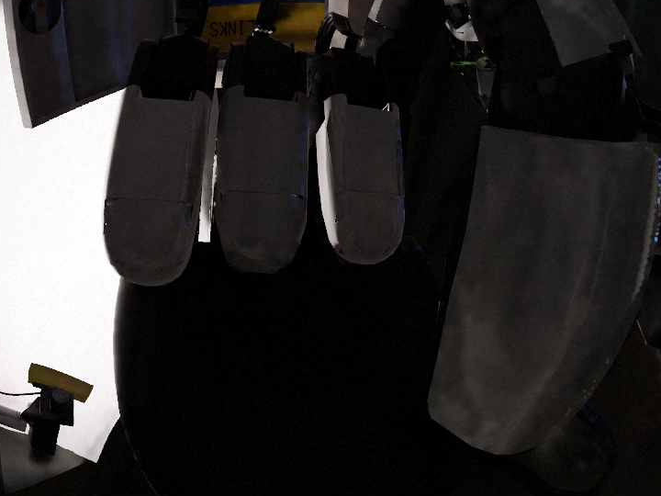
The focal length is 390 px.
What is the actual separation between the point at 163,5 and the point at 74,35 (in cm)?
13.0

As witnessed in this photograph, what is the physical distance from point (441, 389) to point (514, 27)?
0.057 m

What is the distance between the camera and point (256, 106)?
2.53 inches

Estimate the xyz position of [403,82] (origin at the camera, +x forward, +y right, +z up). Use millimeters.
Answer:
(102, 20, 47)

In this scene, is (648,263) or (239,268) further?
(239,268)

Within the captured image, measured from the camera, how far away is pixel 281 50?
0.077 metres

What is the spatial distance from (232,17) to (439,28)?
0.397m

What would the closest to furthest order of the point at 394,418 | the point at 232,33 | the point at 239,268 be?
the point at 239,268 < the point at 394,418 < the point at 232,33

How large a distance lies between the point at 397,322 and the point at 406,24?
0.251 feet

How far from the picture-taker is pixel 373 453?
0.231 feet

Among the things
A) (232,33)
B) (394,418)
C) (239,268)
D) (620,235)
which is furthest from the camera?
(232,33)

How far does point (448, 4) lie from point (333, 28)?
0.033 meters

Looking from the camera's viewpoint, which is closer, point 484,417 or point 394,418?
point 484,417

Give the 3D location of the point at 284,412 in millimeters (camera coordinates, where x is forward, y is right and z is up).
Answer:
(72, -9, -32)

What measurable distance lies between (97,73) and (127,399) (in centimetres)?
37.9

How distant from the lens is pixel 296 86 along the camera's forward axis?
0.077 m

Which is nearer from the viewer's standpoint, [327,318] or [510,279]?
[510,279]

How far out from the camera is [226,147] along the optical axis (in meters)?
0.062

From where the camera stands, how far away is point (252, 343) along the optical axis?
81 millimetres

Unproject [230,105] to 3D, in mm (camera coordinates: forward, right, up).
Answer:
(64, -17, 24)

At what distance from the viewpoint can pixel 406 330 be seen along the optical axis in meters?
0.093

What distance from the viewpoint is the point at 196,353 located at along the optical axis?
0.248ft

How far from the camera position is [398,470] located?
69 millimetres
